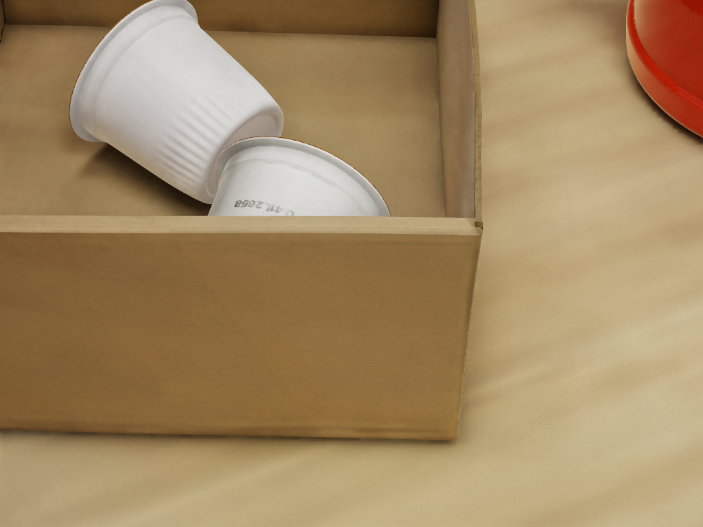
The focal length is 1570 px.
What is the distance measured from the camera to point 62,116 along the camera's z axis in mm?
479

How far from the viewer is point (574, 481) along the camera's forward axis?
0.389 meters

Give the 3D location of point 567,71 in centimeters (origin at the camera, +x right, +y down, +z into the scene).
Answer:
(6.9, -6.2, 50.7)

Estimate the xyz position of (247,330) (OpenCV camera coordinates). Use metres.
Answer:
(-0.024, 0.016, 0.368)

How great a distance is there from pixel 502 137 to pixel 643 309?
0.080 m

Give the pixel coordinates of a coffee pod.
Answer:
[160, 60]

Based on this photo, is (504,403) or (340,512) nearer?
(340,512)

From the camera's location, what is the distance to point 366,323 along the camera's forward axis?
367 millimetres

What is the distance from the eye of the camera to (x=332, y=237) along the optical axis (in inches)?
13.70

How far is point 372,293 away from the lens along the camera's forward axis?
360mm

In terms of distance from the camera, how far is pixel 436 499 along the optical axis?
0.384 m

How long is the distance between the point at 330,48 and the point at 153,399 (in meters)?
0.165

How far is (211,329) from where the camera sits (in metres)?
0.368

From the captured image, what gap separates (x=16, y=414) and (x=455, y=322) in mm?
112

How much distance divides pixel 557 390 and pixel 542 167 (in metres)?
0.088

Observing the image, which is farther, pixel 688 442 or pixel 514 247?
pixel 514 247

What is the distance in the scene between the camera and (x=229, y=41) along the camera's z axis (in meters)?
0.509

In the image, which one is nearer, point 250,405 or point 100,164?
point 250,405
